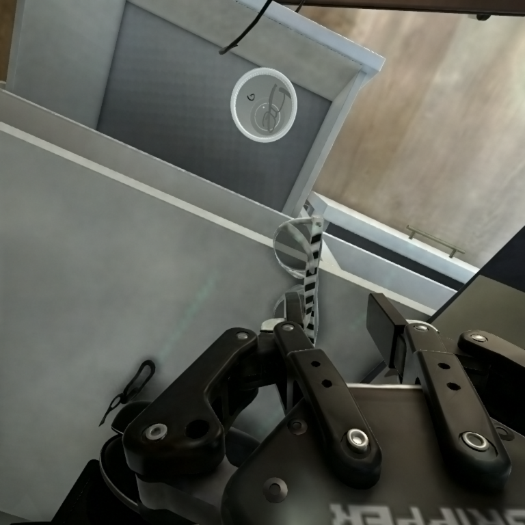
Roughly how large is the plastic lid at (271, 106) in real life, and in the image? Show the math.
Actual size ≈ 11.7 cm
Edges: (231, 97), (296, 113)
Size in pixels = √((296 - 231)² + (113 - 97)²) = 67 px
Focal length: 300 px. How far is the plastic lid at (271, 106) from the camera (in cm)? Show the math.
Depth = focal length × actual size / size in pixels = 300 × 11.7 / 67 = 52.4 cm
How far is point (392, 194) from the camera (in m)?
0.828
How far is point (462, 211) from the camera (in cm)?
83.4
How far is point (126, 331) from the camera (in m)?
0.288
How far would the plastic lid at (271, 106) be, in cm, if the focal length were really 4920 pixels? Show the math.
Depth = focal length × actual size / size in pixels = 4920 × 11.7 / 67 = 859.2 cm
